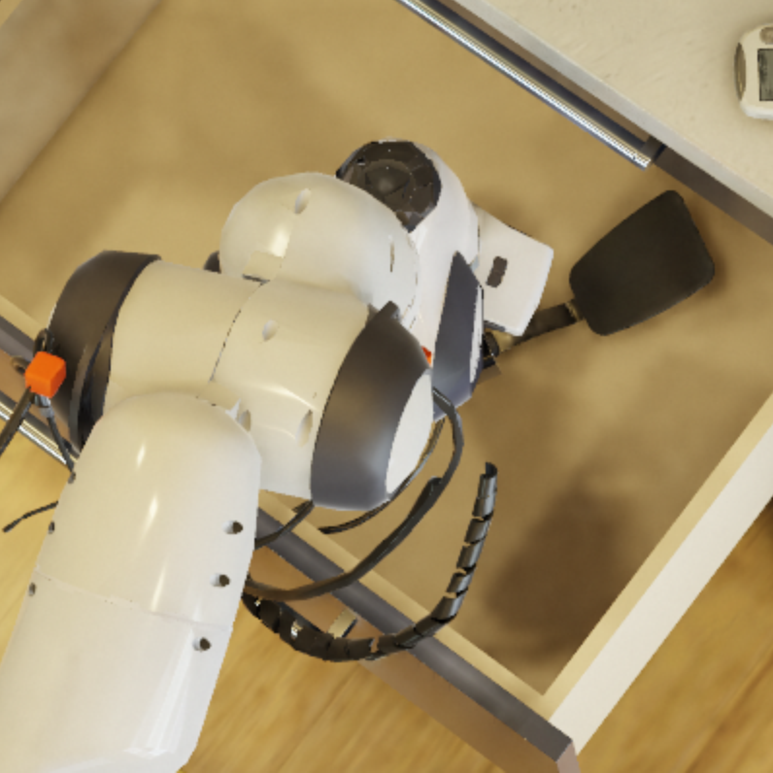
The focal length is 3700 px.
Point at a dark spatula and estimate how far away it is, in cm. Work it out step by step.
Location: (604, 282)
Edges: (577, 260), (624, 330)
Size in the image = sqrt((624 - 577)^2 + (330 - 260)^2) = 84 px
True size ≈ 6.6 cm
Depth = focal length * true size / size in the image = 3700 * 6.6 / 84 = 290.7 cm
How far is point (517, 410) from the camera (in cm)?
276.6
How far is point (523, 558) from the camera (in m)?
2.738
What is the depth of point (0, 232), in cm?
284.2
